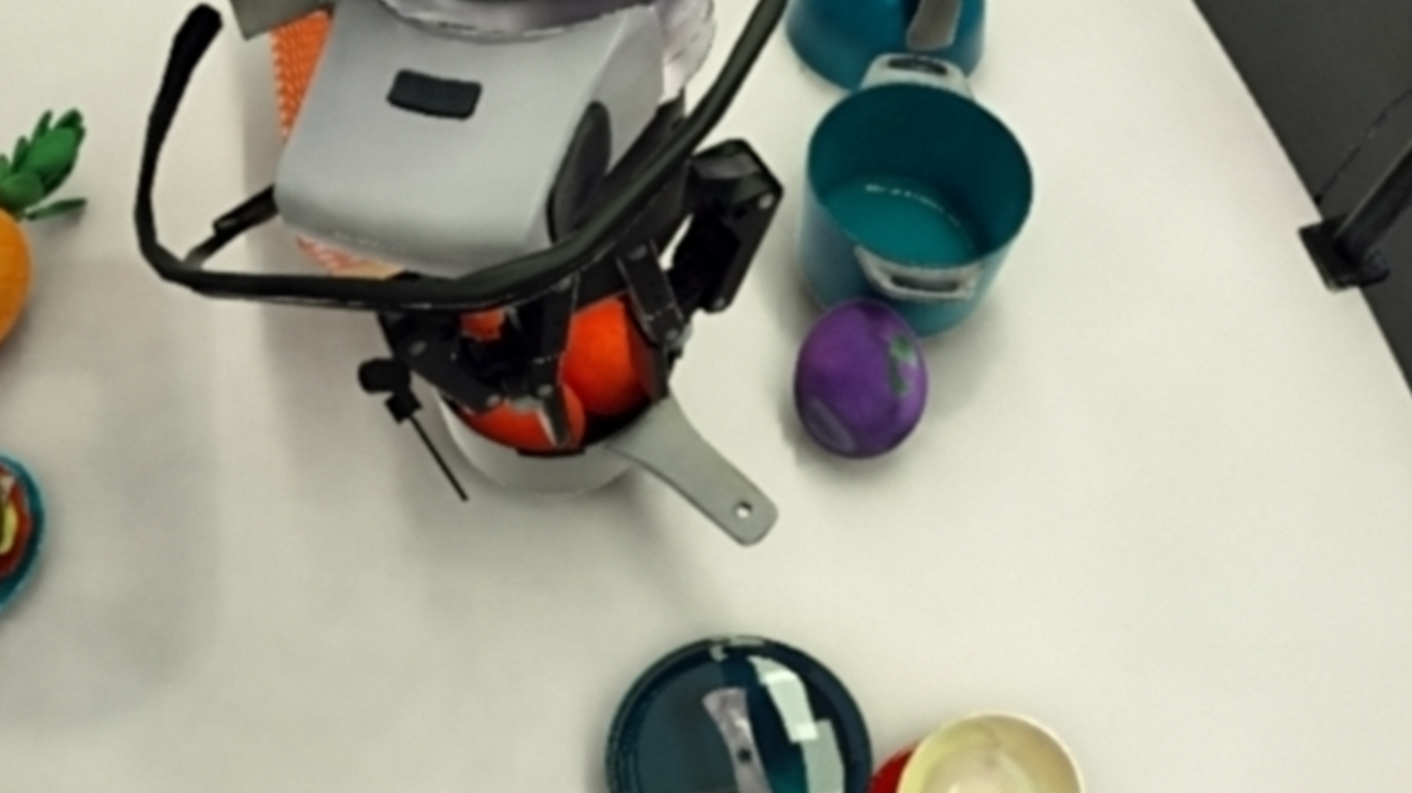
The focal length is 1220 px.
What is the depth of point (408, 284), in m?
0.224
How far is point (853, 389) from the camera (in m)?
0.554
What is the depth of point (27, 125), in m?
0.705
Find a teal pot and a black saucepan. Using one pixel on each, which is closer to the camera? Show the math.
Teal pot: pixel (927, 225), depth ≈ 65.9 cm
Black saucepan: pixel (651, 434), depth ≈ 51.9 cm
Compare the depths: 51.9 < 65.9
Closer: black saucepan
